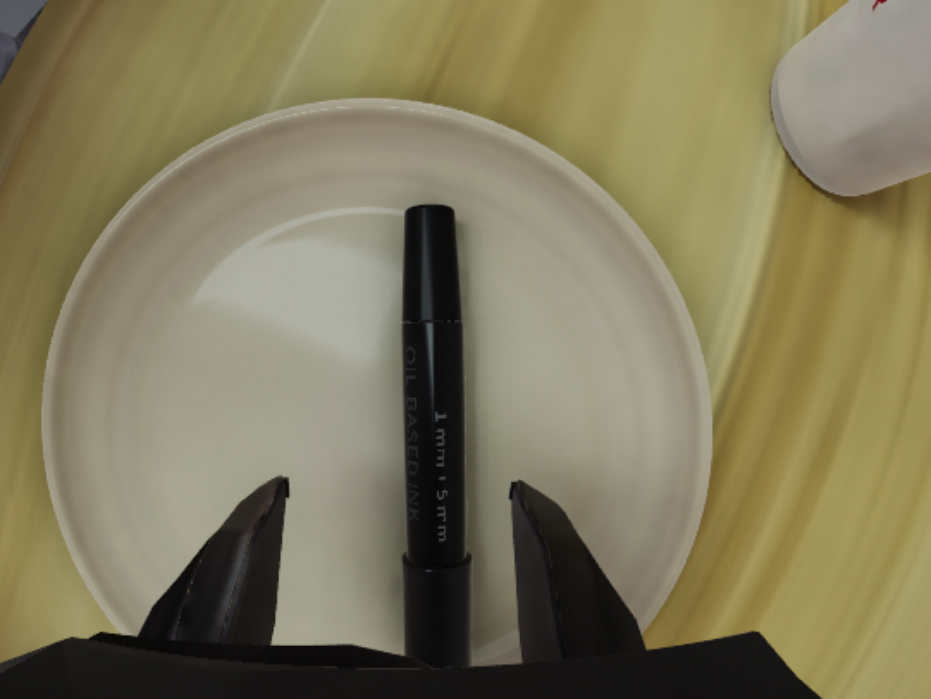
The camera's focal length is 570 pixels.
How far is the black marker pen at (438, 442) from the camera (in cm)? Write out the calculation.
Real size ~ 1.6 cm
Edge pixels: (404, 444), (466, 442)
Size in the image = sqrt((466 - 404)**2 + (444 - 442)**2) = 62 px
Depth = focal length * real size / size in the image = 570 * 1.6 / 62 = 14.7 cm
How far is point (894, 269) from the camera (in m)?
0.162
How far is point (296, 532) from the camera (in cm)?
15.6
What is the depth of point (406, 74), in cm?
17.0
